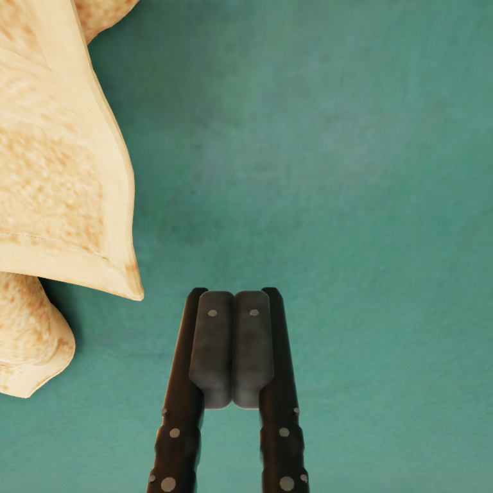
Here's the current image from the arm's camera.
### Which is closer, the spot at [120, 237] or the spot at [244, 253], to the gripper fingertips?
The spot at [120, 237].

### Would moving the gripper 5 inches in its pointing direction leave it still before the spot at [251, 263]? Yes or no?
No.

